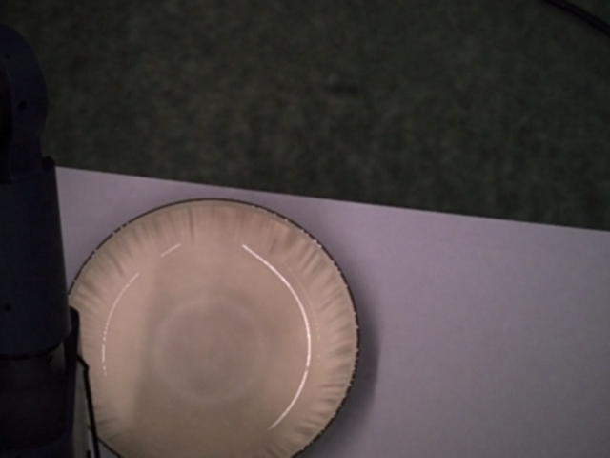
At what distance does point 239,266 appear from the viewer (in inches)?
46.04

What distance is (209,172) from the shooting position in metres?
1.857

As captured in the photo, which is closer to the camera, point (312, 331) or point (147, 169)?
point (312, 331)

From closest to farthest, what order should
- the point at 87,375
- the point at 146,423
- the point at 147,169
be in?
the point at 87,375 < the point at 146,423 < the point at 147,169

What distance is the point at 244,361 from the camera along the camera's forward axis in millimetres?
1147

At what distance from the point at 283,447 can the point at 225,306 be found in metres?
0.100

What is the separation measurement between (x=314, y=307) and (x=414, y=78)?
77.6 centimetres

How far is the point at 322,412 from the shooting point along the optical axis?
3.674 feet

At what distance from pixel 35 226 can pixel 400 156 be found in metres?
1.042

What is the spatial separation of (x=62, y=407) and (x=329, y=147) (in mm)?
1028

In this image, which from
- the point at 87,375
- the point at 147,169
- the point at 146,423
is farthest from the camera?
the point at 147,169

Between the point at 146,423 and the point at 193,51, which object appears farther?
the point at 193,51

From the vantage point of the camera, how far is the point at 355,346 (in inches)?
44.27

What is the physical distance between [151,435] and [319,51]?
0.843m

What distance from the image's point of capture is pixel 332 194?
1852 mm

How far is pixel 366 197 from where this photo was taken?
1.852 m

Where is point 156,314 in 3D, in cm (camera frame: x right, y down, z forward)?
(-9.1, 5.2, 115.7)

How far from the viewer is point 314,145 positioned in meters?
1.871

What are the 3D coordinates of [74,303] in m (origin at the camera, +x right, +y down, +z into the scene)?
(-0.139, 0.045, 1.139)

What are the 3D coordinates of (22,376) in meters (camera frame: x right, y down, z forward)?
(-0.132, 0.069, 0.880)

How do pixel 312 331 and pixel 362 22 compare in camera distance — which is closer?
pixel 312 331

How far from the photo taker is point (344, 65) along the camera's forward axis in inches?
74.92

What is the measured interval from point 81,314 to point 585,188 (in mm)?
834
